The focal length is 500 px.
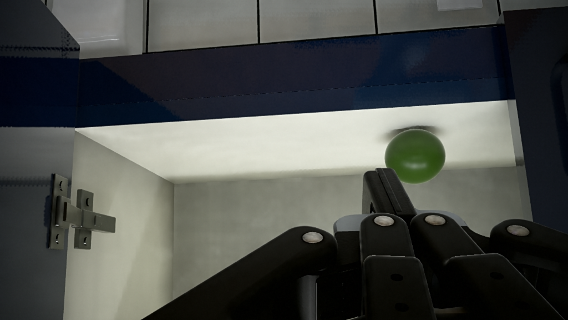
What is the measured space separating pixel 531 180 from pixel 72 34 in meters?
0.698

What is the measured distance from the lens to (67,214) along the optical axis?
1.392 ft

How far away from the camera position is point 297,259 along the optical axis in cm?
11.2

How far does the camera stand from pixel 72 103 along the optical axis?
463 millimetres

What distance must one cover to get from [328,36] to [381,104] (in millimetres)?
420

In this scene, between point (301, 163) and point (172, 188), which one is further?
point (172, 188)

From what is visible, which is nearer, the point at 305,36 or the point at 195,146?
the point at 195,146

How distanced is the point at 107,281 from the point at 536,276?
51.0 centimetres

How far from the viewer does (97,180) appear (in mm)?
538

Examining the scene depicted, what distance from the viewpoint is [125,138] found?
1.740ft

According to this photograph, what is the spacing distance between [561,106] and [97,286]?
47.6 cm

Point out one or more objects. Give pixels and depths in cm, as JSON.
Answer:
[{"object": "green fruit", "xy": [426, 157], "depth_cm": 50.0}]

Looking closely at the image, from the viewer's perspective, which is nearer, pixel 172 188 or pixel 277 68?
pixel 277 68

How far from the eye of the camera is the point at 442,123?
51.3cm

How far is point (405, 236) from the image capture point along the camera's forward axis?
118 mm

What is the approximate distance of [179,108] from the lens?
0.480m

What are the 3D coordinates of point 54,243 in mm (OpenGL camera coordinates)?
(-189, -69, -412)

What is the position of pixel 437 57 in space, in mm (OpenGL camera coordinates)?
(143, 95, -464)
